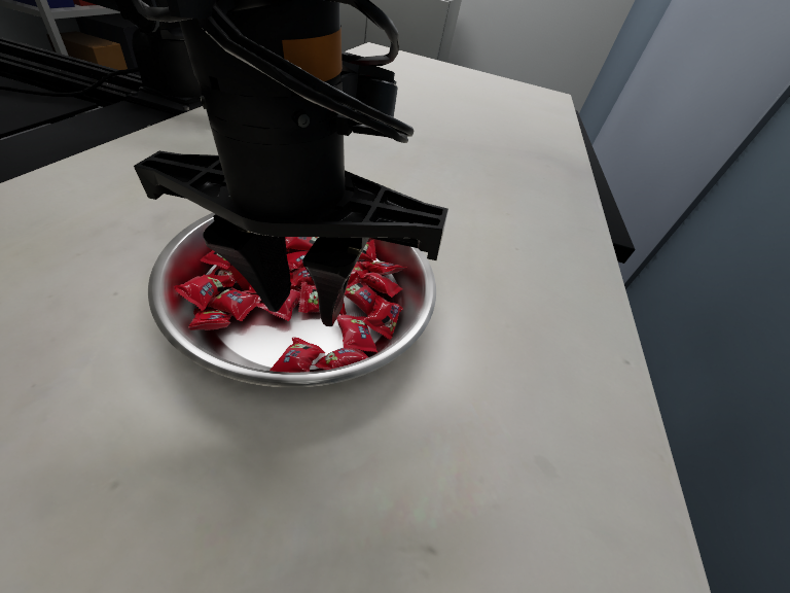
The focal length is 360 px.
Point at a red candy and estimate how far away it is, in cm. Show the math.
Position in the image: (379, 282)
Edges: (357, 271), (398, 292)
Apparent size = sqrt((398 - 357)^2 + (292 - 271)^2) = 46 px
True size: about 4.4 cm
Depth = focal length * true size / apparent size = 360 * 4.4 / 46 = 34.4 cm
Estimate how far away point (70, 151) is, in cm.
47.8
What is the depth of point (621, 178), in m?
1.276
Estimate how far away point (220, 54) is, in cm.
11.9
